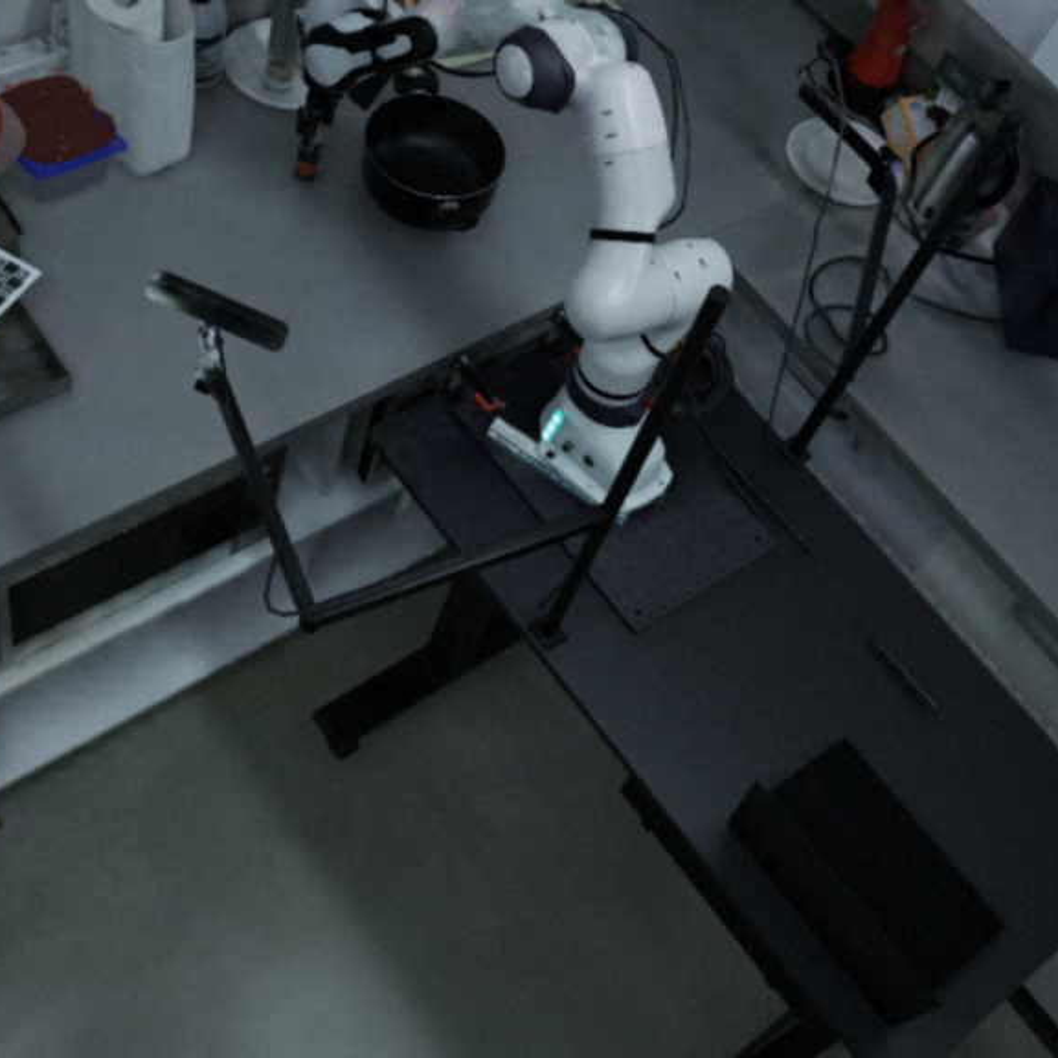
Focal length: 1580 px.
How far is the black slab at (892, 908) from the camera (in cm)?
208.4
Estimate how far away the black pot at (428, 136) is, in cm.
274.4
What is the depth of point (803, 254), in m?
2.88
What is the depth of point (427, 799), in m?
3.13
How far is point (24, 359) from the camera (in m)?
2.36
